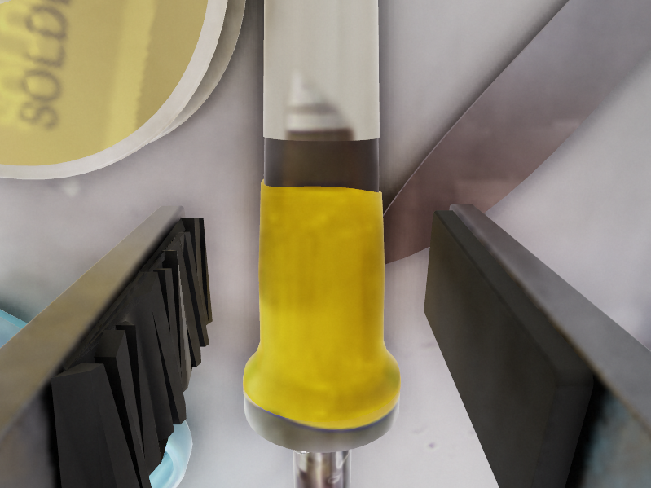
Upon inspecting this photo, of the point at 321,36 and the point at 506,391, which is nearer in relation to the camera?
the point at 506,391

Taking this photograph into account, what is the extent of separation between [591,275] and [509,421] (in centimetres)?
7.4

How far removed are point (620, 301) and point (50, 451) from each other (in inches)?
4.56

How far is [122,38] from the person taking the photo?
0.239 feet

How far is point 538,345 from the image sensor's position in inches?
1.74

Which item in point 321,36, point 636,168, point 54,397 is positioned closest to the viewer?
point 54,397

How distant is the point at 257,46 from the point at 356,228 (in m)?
0.038

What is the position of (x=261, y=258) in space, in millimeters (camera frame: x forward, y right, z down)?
(88, -11, 3)

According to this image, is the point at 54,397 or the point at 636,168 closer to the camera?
the point at 54,397

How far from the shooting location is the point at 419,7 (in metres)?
0.093

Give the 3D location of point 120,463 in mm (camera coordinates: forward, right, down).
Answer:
(44, -18, 20)

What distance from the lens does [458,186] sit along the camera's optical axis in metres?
0.101

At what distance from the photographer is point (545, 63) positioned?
0.304ft

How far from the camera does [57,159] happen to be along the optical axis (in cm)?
7.8

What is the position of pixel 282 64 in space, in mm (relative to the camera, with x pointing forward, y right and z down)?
(77, -6, -26)

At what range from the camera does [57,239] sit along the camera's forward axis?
0.345 feet

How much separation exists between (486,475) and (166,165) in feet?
0.362

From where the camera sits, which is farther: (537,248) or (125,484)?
(537,248)

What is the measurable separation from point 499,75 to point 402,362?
0.209 feet

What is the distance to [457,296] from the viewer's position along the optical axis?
6.9 centimetres

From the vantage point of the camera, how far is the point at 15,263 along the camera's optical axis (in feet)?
0.350

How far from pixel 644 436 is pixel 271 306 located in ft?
0.202

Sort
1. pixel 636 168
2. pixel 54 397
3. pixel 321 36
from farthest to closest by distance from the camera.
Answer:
pixel 636 168 > pixel 321 36 > pixel 54 397
